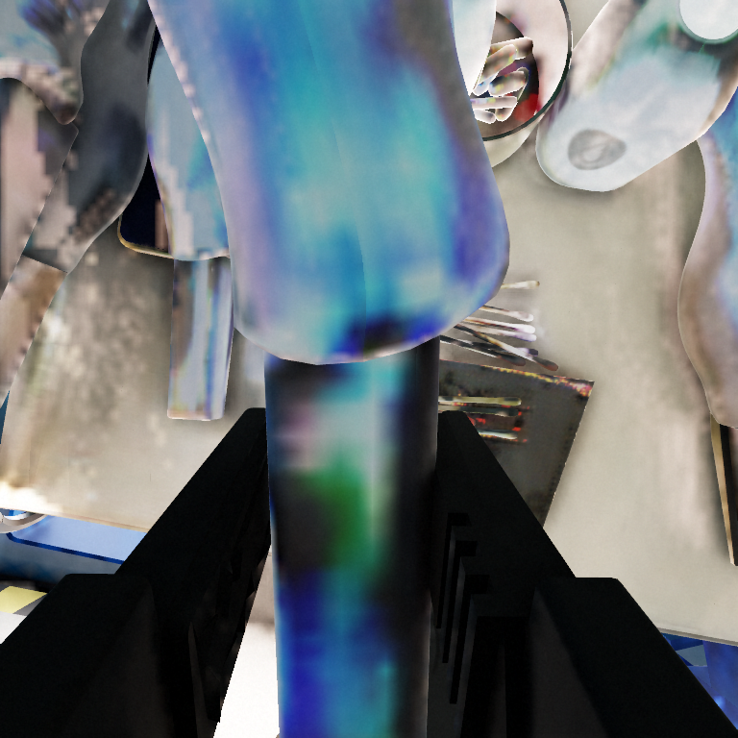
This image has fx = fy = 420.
Which one is closer up, the model leg at (335,114) or the swab at (545,364)?
=> I'd say the model leg.
Which one is closer up, the spot at (260,282) or the spot at (221,401)?
=> I'd say the spot at (260,282).
Which one is closer up, the spot at (138,250) or the spot at (207,156)?
=> I'd say the spot at (207,156).
Which one is closer up, the spot at (553,10) or the spot at (268,17)?
=> I'd say the spot at (268,17).
The model leg at (335,114) and the spot at (207,156): distance? No need to be exact.
=> roughly 16 centimeters
how far away is the spot at (130,727) from the camera in this shot
No need to be exact.
=> Estimated at 3 centimeters.
